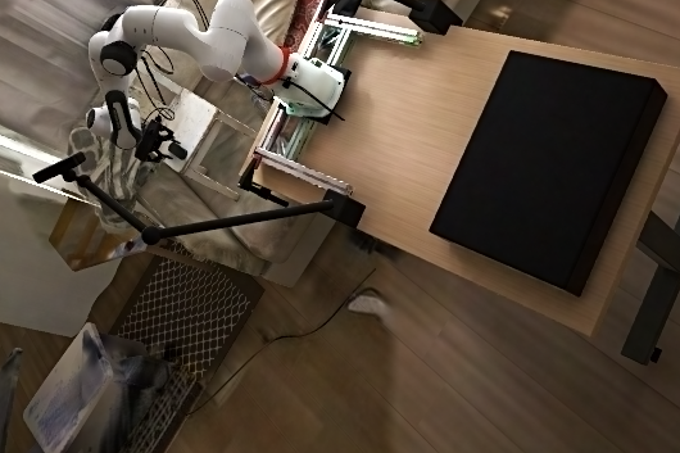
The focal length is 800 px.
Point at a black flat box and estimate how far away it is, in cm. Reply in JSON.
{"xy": [575, 128], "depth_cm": 173.3}
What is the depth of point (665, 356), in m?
2.238
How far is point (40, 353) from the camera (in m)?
4.121
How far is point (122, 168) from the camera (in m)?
3.030
